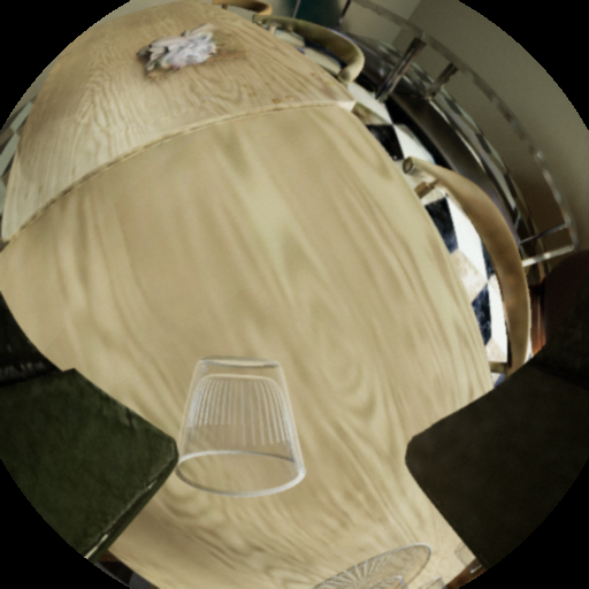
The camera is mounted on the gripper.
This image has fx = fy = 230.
The camera is separated from the clear glass at 220,435 by 10.0 cm.
Pointing the fingers straight at the spot at 99,163 calls for a shift of 22.3 cm left and 20.7 cm up.
The gripper-frame move from the fingertips to the spot at 112,125 is 23.8 cm left, 27.8 cm up and 9.8 cm forward.
